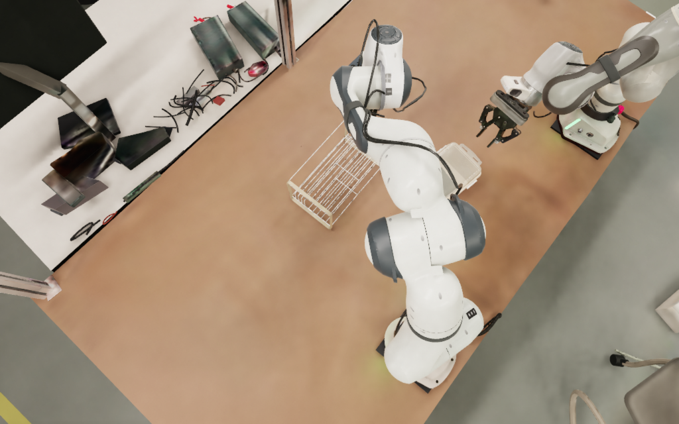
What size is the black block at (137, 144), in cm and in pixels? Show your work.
True size ≈ 18.2 cm
Edge pixels: (117, 159), (161, 127)
Size in pixels = √((161 - 117)² + (159 - 127)²) = 54 px
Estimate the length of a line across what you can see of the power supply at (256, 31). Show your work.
True size ≈ 23.8 cm
Edge pixels: (235, 6), (274, 51)
Size in pixels = √((274 - 235)² + (51 - 6)²) = 60 px
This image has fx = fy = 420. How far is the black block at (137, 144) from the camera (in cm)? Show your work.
Depth = focal length × true size / size in pixels = 420 × 18.2 / 54 = 141.6 cm
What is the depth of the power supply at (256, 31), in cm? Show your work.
Depth = focal length × true size / size in pixels = 420 × 23.8 / 60 = 166.6 cm
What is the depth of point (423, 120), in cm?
157.7
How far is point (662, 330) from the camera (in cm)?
208.3
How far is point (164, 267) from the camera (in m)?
1.371
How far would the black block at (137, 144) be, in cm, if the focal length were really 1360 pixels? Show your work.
Depth = focal length × true size / size in pixels = 1360 × 18.2 / 54 = 458.4 cm
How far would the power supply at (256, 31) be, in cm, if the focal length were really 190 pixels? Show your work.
Depth = focal length × true size / size in pixels = 190 × 23.8 / 60 = 75.4 cm
